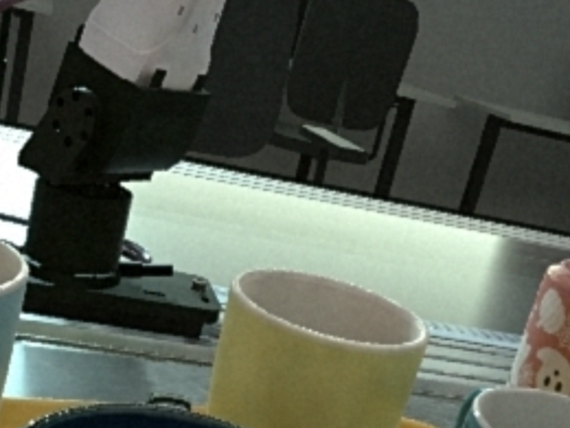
(1) Checking: how far is the point at (x=544, y=361) from my camera right now? No need to be exact.
Solution: approx. 50 cm
(2) Say the depth of the point at (x=180, y=9). No need to be exact.
Solution: approx. 52 cm
(3) What's the 3D distance the point at (x=106, y=42) to the point at (x=88, y=257)? No need to be exact.
Solution: approx. 13 cm
(4) Is the camera more than 20 cm away from the point at (x=299, y=422)? (Y/N)
Solution: Y
(5) The point at (x=88, y=257) is how far from the camera? No need to be exact.
Solution: approx. 58 cm
(6) Checking: how far is the point at (x=180, y=9) from the point at (x=180, y=345)? No need to be exact.
Solution: approx. 21 cm
